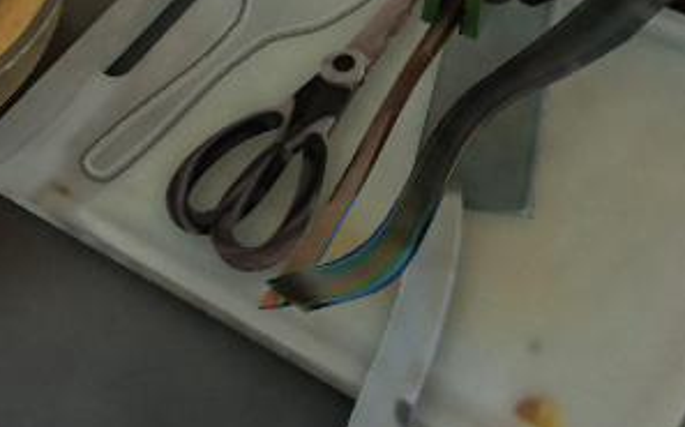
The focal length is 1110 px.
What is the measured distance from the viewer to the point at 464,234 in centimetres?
49.8

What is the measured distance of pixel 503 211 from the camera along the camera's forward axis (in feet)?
1.636

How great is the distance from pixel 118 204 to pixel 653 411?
256 mm

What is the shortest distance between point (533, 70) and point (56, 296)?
0.787 ft

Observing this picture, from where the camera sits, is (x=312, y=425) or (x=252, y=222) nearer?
(x=312, y=425)

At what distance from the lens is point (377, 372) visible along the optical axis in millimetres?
455

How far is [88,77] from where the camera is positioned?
56.5 cm

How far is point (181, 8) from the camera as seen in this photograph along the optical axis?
1.980 ft

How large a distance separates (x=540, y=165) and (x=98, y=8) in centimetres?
26.1

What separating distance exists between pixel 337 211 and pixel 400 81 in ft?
0.224

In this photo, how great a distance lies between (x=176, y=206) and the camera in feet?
1.664

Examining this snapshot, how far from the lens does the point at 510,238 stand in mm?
494

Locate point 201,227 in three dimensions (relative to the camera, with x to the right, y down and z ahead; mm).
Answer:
(-63, 6, 502)

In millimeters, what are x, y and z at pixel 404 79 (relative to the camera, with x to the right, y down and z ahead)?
(27, -57, 473)

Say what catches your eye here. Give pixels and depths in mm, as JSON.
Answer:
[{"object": "translucent rice spoon", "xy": [305, 1], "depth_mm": 574}, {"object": "black kitchen shears", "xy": [296, 118], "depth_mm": 526}]

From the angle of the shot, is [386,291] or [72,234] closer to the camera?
[386,291]

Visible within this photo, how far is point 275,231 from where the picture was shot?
1.635 feet
